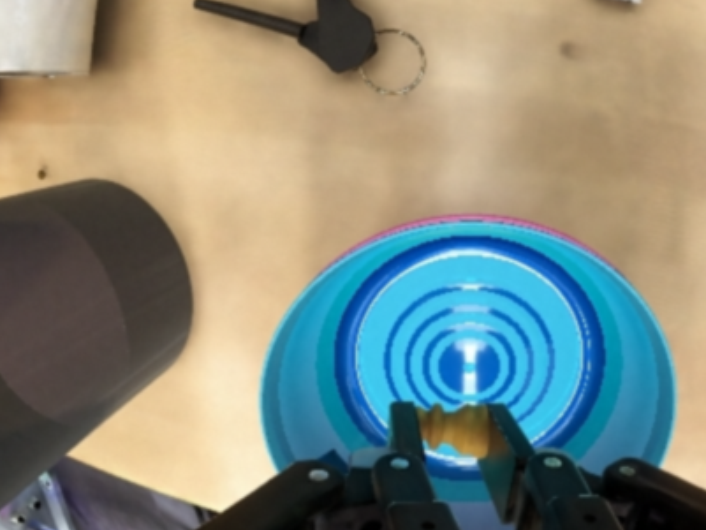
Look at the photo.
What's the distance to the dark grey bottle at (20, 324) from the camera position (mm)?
Estimated at 118 millimeters.
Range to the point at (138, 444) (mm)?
About 238 millimeters.
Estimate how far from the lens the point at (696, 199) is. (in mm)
Somewhere near 156 millimeters.
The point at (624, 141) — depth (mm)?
Roughly 157 millimeters from the viewpoint.
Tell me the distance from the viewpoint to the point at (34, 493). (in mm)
Looks like 503 millimeters.
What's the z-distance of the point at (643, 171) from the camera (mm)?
It's roughly 158 millimeters from the lens.
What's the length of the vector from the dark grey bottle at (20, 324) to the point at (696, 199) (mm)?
About 212 millimeters apart.
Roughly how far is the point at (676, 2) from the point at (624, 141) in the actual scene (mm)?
Estimated: 54 millimeters.
